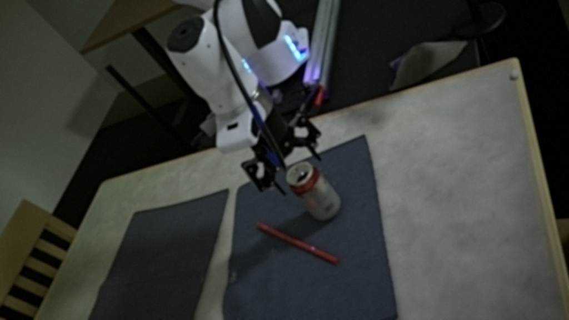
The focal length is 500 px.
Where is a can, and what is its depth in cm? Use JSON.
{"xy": [320, 207], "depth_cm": 93.2}
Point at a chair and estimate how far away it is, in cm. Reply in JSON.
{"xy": [26, 231], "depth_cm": 142.0}
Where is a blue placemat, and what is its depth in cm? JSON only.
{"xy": [183, 247], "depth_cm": 114.5}
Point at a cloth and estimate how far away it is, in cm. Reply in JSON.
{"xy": [408, 73], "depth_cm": 114.0}
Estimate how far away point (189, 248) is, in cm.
113.1
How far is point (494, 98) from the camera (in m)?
0.951
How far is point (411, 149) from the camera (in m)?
0.977
